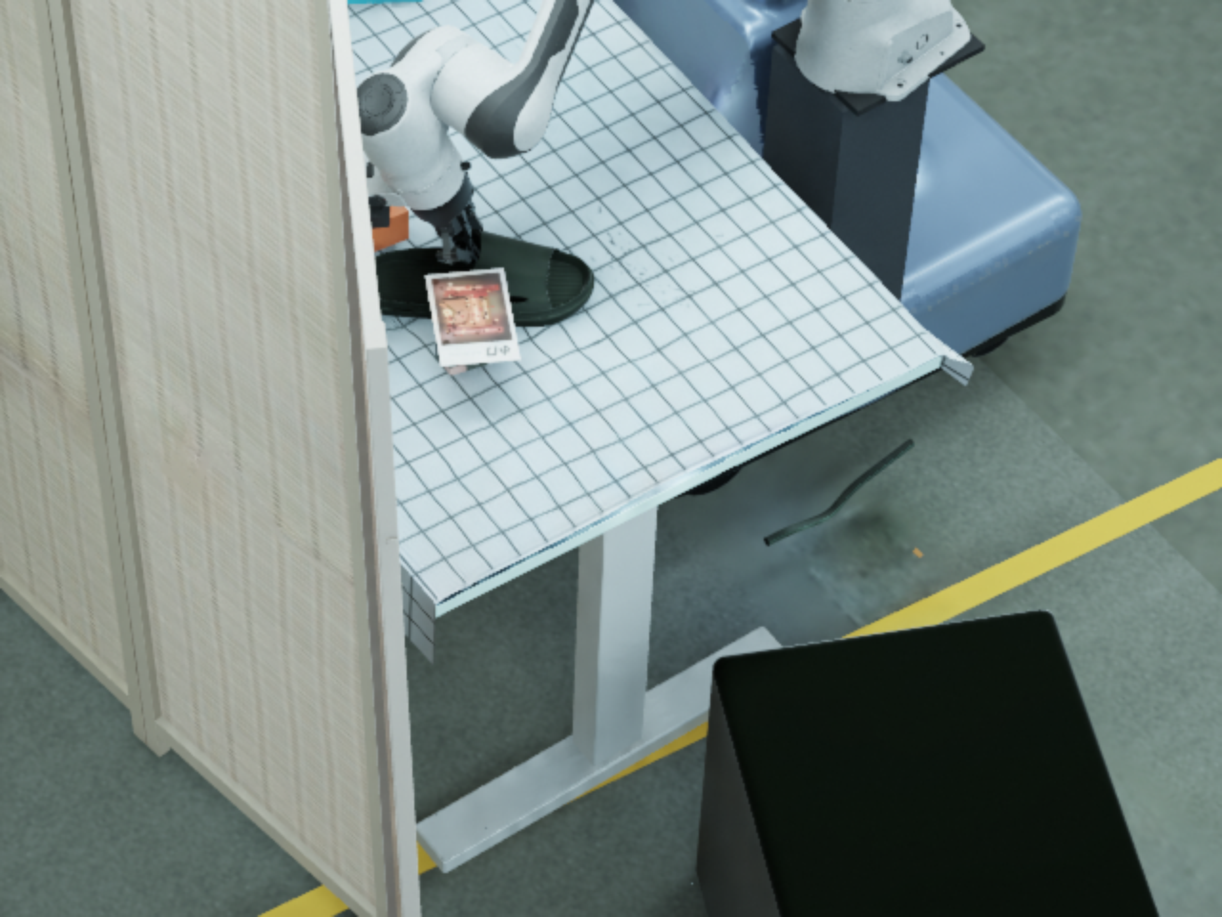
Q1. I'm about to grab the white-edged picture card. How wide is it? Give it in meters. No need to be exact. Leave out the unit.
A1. 0.1

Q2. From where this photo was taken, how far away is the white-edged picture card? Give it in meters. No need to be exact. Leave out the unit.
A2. 4.2

